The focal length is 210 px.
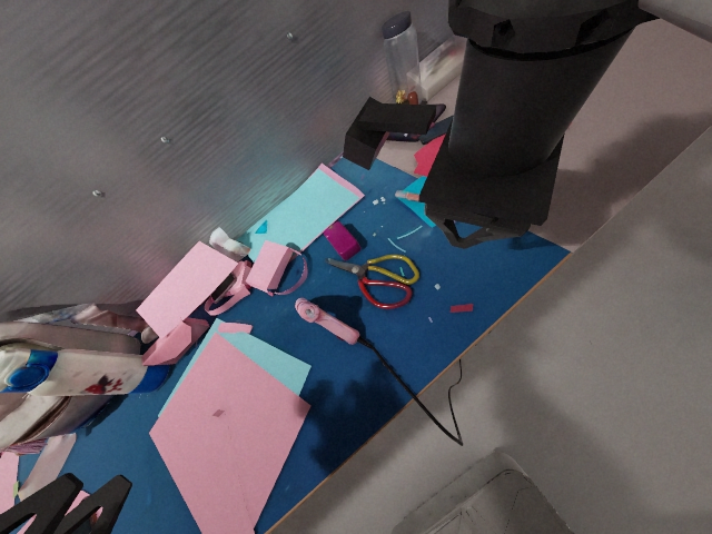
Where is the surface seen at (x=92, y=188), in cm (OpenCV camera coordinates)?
(-50.7, -15.1, 40.8)

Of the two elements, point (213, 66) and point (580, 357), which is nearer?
point (213, 66)

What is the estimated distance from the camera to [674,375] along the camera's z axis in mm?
680

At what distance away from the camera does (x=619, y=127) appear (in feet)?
1.183

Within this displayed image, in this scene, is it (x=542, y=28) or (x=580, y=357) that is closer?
(x=542, y=28)

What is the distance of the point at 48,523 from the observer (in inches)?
4.49

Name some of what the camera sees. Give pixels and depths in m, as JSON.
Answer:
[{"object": "scissors", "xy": [361, 276], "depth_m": 0.402}, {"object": "pink box", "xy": [264, 277], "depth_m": 0.459}, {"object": "large pink paper sheet", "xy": [217, 376], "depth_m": 0.423}, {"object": "pink hot glue gun", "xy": [308, 307], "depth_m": 0.307}, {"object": "white water bottle", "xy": [28, 369], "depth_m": 0.317}, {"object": "large light blue paper sheet", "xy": [292, 228], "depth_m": 0.555}]

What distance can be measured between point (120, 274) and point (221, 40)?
0.559 metres

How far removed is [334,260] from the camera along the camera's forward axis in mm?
445

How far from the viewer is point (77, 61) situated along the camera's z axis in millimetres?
322

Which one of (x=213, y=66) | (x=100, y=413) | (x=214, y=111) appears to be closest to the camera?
(x=213, y=66)

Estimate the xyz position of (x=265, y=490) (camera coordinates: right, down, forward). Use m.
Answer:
(-0.129, 0.317, 0.301)

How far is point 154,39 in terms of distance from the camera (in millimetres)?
347

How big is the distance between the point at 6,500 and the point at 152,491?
485 mm

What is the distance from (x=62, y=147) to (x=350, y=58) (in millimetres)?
595

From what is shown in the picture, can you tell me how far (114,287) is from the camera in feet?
1.729

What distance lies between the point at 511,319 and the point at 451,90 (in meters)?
0.883

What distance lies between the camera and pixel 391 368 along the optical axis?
0.312 m
